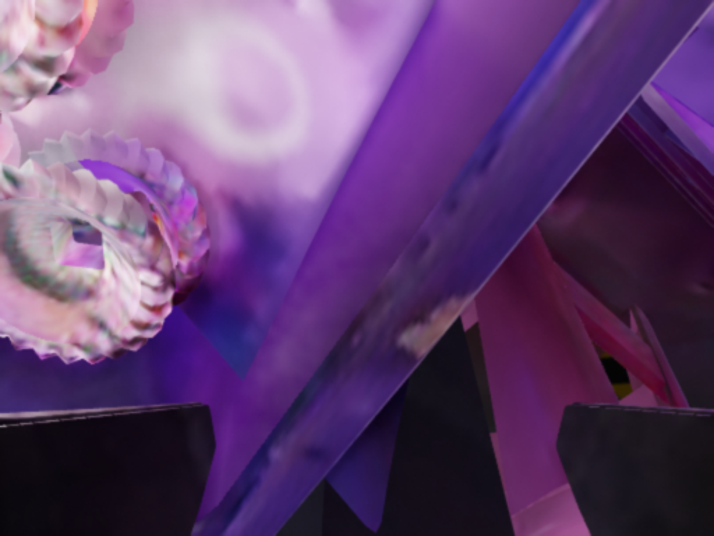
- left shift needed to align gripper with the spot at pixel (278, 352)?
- Yes.
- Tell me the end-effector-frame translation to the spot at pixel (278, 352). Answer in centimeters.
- Shift 2.8 centimeters left, 1.8 centimeters down and 4.5 centimeters forward.
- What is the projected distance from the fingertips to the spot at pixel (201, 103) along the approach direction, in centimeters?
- 9.8 centimeters in the pointing direction.
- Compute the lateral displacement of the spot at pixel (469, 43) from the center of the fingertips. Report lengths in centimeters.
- Maybe 1.8 centimeters right.
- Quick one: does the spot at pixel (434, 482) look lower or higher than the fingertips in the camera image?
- In the camera image, the spot at pixel (434, 482) appears lower than the fingertips.
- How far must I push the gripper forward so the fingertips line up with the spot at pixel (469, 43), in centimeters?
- I'd say 4.9 centimeters.
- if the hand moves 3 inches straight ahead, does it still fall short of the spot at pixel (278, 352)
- No.
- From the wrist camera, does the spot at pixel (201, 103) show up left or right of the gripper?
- Left, judging by the image.
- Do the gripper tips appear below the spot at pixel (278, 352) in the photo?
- Yes.
